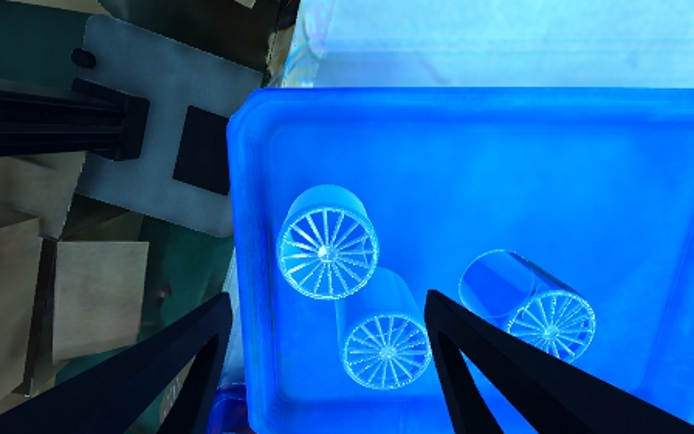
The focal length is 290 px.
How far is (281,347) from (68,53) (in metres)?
1.172

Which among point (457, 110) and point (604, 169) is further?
point (604, 169)

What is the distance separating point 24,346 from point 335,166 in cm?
102.9

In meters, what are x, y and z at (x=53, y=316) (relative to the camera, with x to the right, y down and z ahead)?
(-0.736, 0.246, 0.707)

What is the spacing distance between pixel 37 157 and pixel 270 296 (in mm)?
734

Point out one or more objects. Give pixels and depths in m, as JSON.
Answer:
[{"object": "clear housing", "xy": [493, 298], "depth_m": 0.183}]

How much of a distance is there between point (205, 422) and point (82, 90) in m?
0.831

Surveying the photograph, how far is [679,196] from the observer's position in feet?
0.705

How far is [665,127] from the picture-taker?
20.0 cm

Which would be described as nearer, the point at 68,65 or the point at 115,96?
the point at 115,96

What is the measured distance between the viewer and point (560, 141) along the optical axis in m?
0.198

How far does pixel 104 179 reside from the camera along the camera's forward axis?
2.459 feet

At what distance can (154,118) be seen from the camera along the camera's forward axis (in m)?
0.717

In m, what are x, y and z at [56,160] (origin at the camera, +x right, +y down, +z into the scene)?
(-0.623, -0.123, 0.591)

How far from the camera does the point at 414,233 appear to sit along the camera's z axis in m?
0.209

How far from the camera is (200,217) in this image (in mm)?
798

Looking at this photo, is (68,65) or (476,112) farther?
(68,65)

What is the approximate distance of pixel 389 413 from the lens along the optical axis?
0.240 meters
